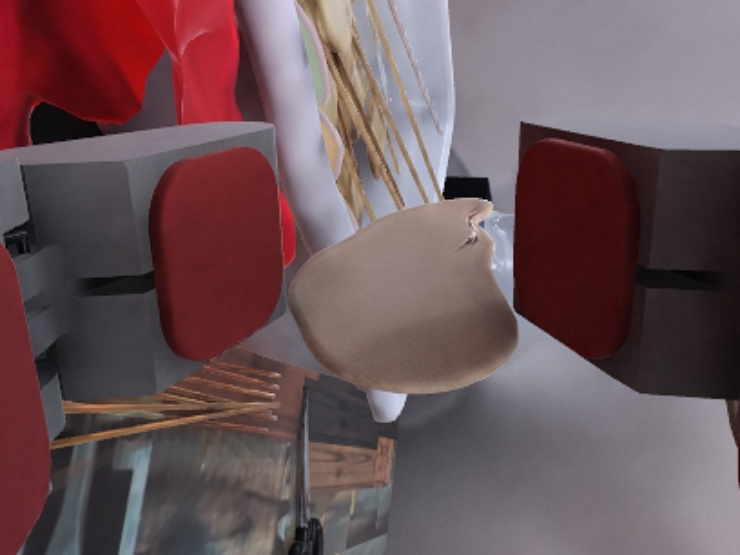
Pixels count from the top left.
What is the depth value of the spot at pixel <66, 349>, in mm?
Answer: 106 millimeters.
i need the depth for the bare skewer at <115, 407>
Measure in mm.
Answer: 286 millimeters.
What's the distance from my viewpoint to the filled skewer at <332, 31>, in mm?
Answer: 295 millimeters.
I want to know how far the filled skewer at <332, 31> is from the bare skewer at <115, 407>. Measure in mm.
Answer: 166 millimeters.
